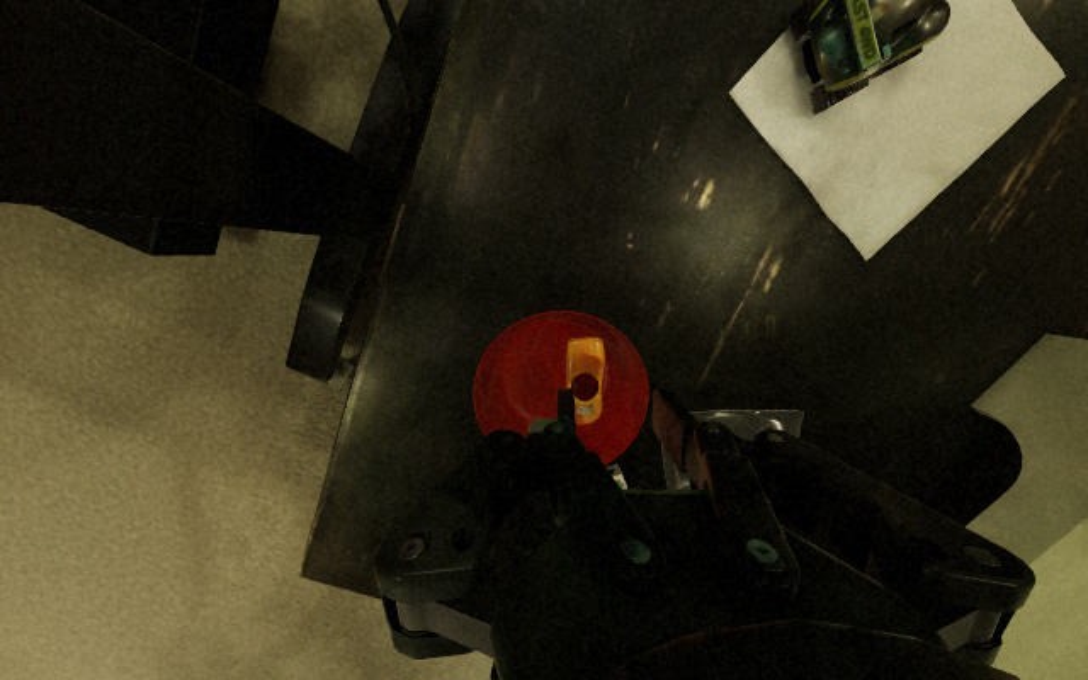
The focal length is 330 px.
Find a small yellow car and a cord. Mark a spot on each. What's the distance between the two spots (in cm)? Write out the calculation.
Small yellow car: pixel (578, 352), depth ≈ 25.1 cm
Cord: pixel (410, 102), depth ≈ 33.5 cm
Difference in the image plane ≈ 29.6 cm
Depth difference = 33.5 − 25.1 = 8.4 cm
Total distance = √(difference in the image plane² + depth difference²) = √(29.6² + 8.4²) = 30.8 cm
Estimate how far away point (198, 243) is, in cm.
53.2
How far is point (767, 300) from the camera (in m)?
0.263
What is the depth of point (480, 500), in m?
0.095
